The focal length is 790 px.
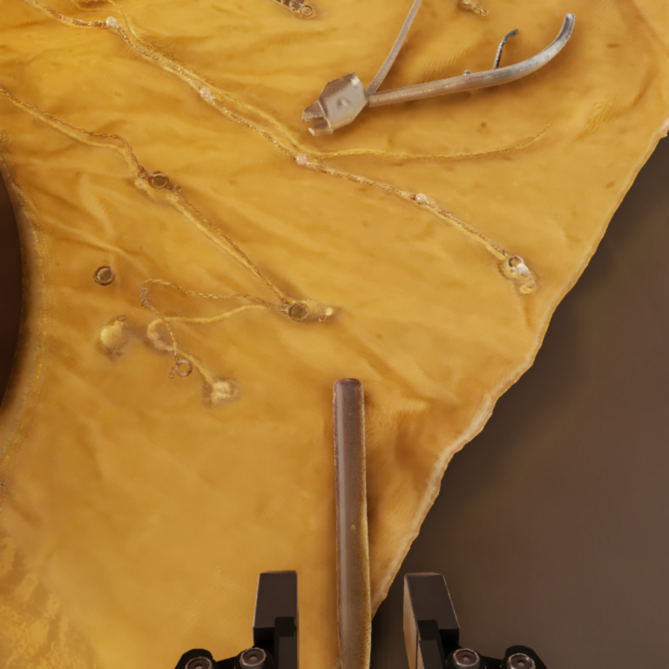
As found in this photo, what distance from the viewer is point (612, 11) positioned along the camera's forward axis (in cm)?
26.5

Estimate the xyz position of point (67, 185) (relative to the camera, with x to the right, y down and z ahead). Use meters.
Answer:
(-0.080, -0.044, 0.236)

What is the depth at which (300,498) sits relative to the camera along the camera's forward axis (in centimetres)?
21.8

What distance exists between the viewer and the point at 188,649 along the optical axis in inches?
8.07

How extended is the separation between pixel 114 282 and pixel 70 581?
85 mm

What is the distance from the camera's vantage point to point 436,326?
0.757 feet

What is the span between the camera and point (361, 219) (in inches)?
9.56

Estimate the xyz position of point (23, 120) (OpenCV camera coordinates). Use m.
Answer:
(-0.095, -0.065, 0.242)

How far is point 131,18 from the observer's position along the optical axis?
25.4 cm

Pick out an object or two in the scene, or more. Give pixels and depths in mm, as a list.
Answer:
- long thin brown rod (354, 542): 206 mm
- metal nippers (340, 92): 246 mm

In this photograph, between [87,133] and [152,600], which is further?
[87,133]

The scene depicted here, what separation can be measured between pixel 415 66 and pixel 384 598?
165 millimetres

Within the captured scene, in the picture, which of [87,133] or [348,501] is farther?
[87,133]

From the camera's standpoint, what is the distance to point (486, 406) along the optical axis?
0.738 ft

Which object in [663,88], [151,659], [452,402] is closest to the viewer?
[151,659]

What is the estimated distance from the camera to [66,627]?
20.6 centimetres

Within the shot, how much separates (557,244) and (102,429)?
14.5cm

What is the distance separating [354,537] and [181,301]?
8.4cm
